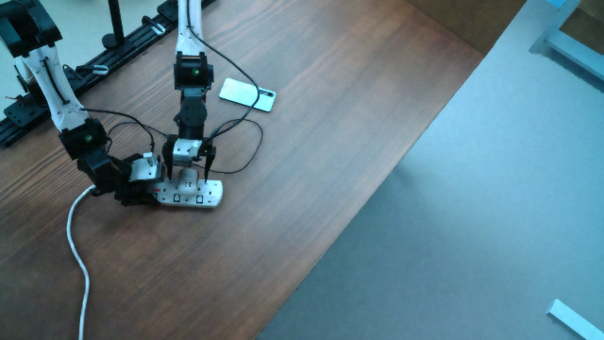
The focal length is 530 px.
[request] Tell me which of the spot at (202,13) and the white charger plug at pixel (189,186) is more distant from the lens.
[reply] spot at (202,13)
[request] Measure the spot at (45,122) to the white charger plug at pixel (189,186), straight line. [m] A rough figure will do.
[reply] 0.4
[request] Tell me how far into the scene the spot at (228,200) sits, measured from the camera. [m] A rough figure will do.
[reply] 1.3
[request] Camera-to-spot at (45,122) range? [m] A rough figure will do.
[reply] 1.3
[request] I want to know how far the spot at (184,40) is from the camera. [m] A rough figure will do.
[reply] 1.1
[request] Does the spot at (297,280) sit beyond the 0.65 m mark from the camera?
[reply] yep
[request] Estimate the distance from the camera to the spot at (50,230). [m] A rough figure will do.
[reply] 1.2
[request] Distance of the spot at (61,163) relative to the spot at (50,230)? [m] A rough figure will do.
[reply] 0.2
